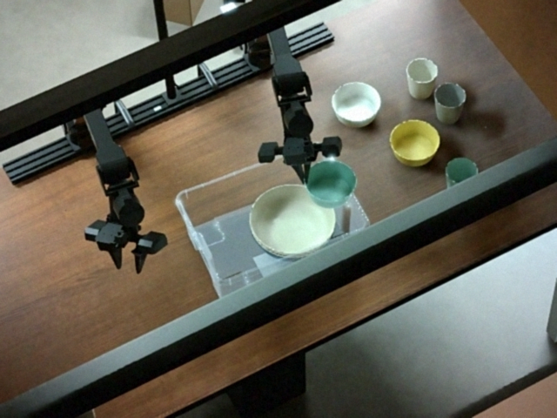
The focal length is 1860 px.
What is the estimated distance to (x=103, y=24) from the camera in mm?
5742

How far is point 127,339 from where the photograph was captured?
4.26 metres

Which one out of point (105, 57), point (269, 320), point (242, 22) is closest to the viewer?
point (242, 22)

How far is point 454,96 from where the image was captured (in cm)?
457.7

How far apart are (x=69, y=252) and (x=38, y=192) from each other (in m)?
0.19

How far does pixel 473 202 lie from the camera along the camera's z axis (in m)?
3.98

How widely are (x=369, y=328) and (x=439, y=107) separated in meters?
0.84

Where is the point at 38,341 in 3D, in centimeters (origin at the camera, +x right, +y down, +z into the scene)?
(-55.1, 30.5, 426.3)

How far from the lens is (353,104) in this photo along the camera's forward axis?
4619mm

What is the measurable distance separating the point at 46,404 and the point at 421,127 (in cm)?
129.3

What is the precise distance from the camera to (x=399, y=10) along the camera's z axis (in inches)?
188.59

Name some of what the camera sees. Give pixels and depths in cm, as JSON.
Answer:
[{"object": "grey cup", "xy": [452, 105], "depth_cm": 460.3}, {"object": "mint green bowl", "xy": [340, 178], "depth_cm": 429.3}, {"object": "yellow bowl", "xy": [415, 144], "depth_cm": 454.8}, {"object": "white cup", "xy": [422, 87], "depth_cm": 457.0}, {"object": "small white bowl", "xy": [357, 111], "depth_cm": 460.7}]

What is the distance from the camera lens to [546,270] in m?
5.21

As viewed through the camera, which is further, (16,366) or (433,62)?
(433,62)

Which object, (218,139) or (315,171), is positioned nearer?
(315,171)

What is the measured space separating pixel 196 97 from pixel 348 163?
42.1 centimetres

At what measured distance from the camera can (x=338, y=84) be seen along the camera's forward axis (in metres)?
4.66

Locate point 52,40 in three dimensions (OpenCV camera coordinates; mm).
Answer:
(-695, -518, 5711)
